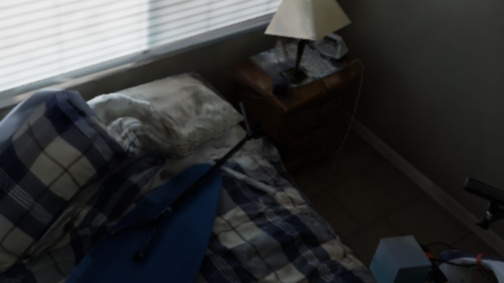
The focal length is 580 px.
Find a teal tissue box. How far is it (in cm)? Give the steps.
Location: (395, 265)
Edges: (376, 279), (424, 252)
Span in the image = sqrt((424 - 376)^2 + (279 - 252)^2) = 55 px
Real span: about 16.9 cm
Depth = focal length * real span / span in the image = 580 * 16.9 / 55 = 178.2 cm
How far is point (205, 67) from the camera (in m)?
3.07
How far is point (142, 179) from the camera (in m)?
2.16
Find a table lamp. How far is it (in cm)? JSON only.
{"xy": [311, 18], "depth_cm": 262.7}
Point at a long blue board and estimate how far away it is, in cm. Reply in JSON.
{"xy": [178, 248], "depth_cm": 200.8}
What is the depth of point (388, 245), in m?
1.72
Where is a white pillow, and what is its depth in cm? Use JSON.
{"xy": [181, 108], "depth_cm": 251.0}
